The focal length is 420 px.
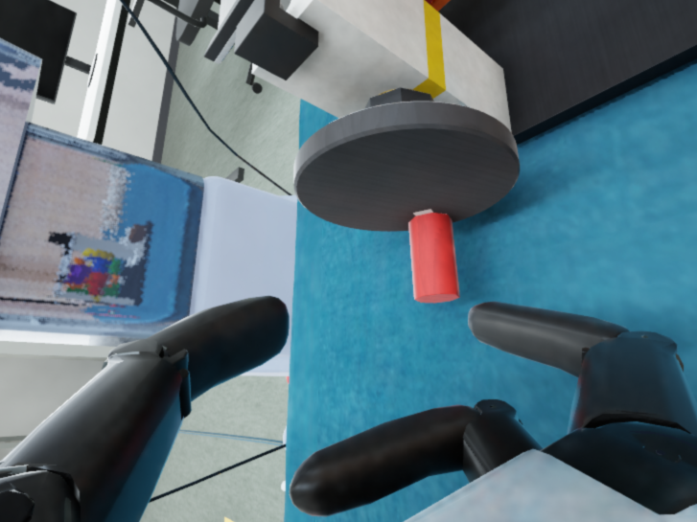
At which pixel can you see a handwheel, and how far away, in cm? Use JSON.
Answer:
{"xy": [369, 174], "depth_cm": 14.6}

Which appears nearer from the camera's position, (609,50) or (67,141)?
(609,50)

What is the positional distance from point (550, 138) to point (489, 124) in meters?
0.074

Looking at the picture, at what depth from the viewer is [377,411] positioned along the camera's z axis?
235 millimetres

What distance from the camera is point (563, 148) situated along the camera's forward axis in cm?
17.7

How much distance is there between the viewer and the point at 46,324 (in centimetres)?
38.2

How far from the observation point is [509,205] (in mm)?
193

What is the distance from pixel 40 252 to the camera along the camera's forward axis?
382mm

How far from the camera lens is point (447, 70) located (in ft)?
0.534

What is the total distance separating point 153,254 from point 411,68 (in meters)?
0.369

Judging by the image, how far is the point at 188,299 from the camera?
1.475ft

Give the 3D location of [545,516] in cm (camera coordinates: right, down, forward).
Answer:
(1.7, 2.2, 3.4)

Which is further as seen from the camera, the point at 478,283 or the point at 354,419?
the point at 354,419

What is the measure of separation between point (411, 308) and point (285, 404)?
1.505 m

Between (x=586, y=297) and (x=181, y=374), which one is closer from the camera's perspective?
(x=181, y=374)

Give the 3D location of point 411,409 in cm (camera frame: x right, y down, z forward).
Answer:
(3.4, 7.8, 21.6)

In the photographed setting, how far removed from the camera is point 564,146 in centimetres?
17.6
